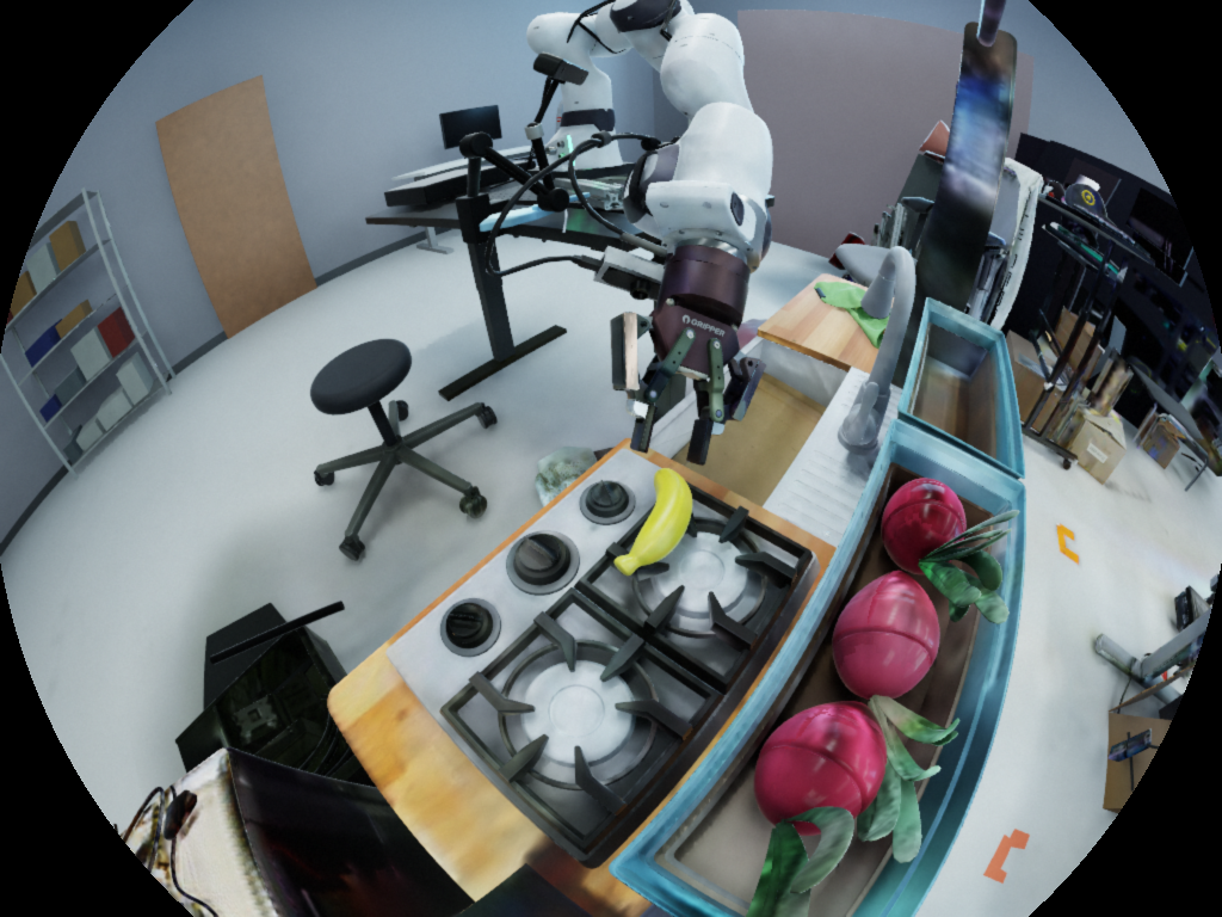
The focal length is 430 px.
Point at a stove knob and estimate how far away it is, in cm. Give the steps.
Position in the image: (539, 551)
Endpoints: (513, 559), (570, 559)
Size in the image = 570 - 513 = 57 px
Real size: about 4.5 cm
Distance = focal length * real size / size in the image = 430 * 4.5 / 57 = 33.9 cm
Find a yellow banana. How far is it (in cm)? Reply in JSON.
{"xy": [665, 525], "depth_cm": 29.7}
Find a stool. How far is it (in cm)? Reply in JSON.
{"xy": [363, 376], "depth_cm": 90.7}
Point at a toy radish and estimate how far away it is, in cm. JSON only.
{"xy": [819, 788], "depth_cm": 9.5}
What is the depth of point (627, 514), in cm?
36.4
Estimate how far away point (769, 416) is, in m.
0.614
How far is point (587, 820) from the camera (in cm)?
19.5
